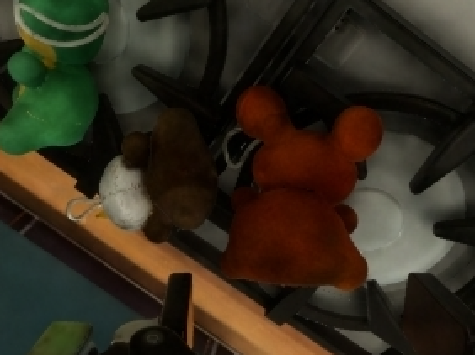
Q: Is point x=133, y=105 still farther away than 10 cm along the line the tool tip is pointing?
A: Nope
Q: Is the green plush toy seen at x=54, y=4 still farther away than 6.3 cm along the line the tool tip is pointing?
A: Nope
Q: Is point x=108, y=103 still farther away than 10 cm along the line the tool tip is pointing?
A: Nope
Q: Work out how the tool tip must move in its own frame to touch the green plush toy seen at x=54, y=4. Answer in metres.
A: The fingertips will meet the green plush toy seen at x=54, y=4 after a gripper-frame move of 0.082 m left, 0.091 m up and 0.030 m forward.
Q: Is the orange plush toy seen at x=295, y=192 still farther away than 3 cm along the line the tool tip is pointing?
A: Nope
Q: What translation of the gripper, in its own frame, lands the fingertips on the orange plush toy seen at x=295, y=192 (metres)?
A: You'd move 0.001 m right, 0.029 m up and 0.016 m forward.
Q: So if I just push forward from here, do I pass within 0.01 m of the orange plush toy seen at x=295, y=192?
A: Nope
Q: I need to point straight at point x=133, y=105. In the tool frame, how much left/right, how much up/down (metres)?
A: To line the gripper up with point x=133, y=105 in its own frame, it should move 0.063 m left and 0.054 m up.
